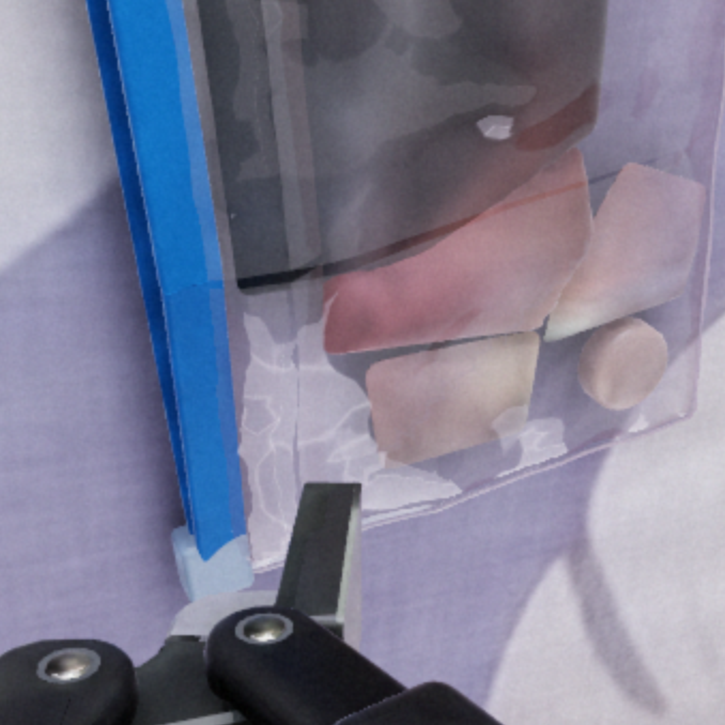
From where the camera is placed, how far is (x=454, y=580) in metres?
0.265

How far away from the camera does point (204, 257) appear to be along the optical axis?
0.582 feet

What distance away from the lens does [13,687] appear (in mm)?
109

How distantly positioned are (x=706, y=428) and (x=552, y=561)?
5.1 cm

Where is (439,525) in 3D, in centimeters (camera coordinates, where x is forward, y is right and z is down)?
(25.5, 1.7, 3.6)

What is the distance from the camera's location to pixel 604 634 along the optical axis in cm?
29.8

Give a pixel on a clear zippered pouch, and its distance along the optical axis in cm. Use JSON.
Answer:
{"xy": [424, 116], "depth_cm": 17.7}

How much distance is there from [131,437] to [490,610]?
0.352ft

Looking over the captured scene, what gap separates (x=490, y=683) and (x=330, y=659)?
0.612ft

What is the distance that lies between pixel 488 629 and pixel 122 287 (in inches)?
5.21

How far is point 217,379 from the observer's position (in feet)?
0.630

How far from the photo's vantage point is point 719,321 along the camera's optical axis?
0.870ft

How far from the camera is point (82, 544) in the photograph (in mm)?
217

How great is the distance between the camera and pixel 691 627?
0.314 metres

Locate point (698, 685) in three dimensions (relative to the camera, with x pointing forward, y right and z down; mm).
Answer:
(328, 98, 94)

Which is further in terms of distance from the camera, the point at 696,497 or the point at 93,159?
the point at 696,497
